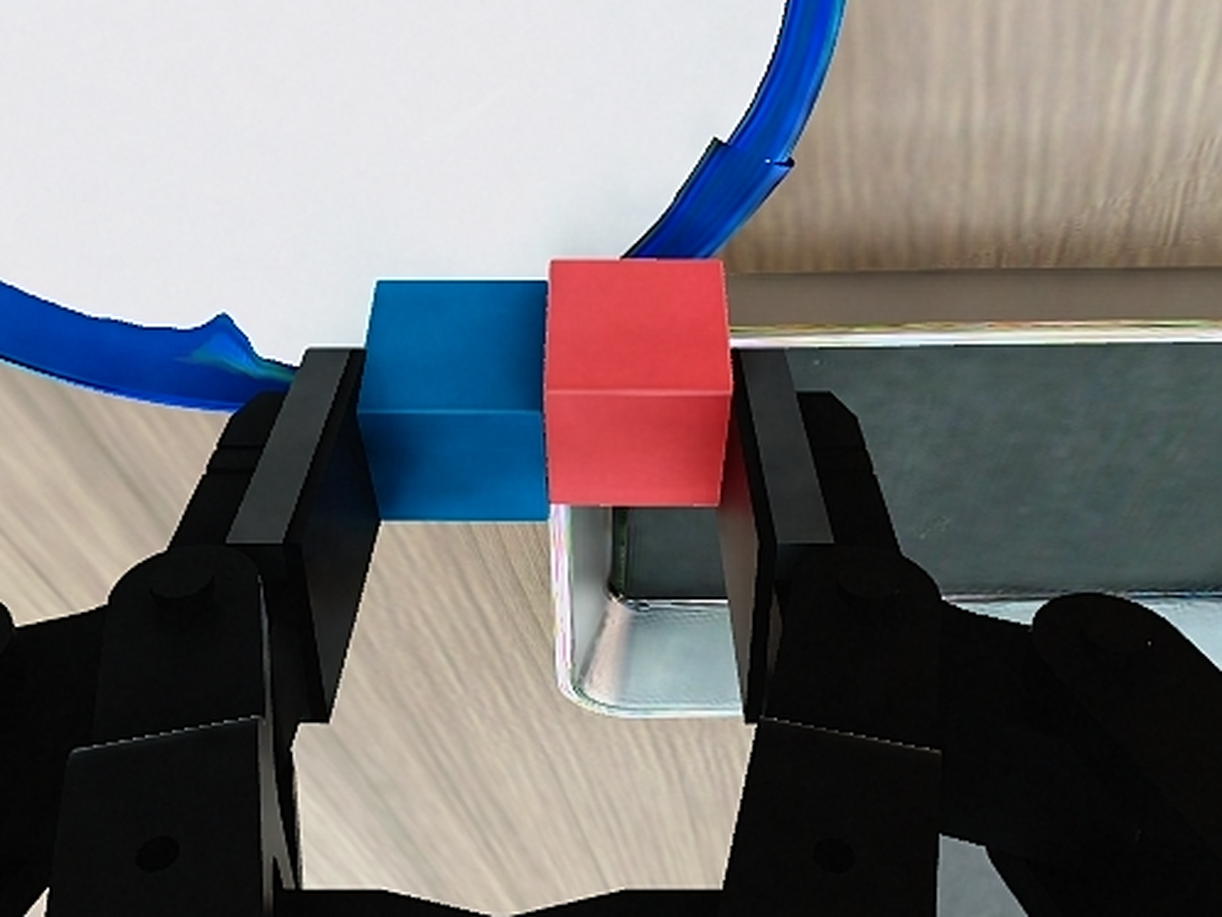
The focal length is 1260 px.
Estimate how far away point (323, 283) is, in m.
0.190
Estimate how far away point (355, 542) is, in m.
0.132
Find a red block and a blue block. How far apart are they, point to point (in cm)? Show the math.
Red block: pixel (640, 369), depth ≈ 13.2 cm
Blue block: pixel (468, 340), depth ≈ 13.9 cm
Difference across the image ≈ 1.9 cm
Depth difference = 13.9 - 13.2 = 0.7 cm
Total distance = √(difference across the image² + depth difference²) = √(1.9² + 0.7²) = 2.0 cm
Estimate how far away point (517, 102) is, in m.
0.182
